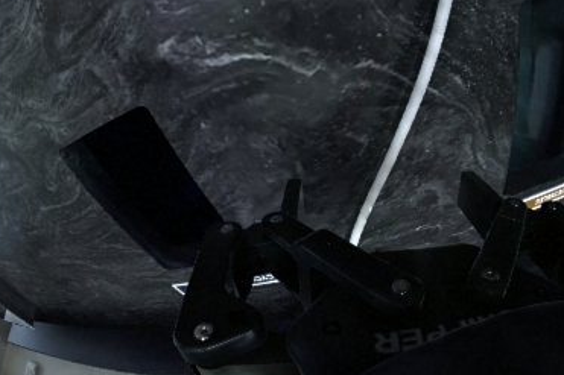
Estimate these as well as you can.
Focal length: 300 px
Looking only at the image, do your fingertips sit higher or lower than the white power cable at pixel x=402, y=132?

lower

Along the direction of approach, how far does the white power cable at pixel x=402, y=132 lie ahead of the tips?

0.050 m

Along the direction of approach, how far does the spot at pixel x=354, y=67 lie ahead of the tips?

0.064 m

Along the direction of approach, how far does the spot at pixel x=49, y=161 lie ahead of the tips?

0.060 m

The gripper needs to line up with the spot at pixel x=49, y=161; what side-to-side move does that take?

0.319 m to the left

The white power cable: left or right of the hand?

right

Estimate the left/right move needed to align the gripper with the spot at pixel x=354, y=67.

0.009 m to the left

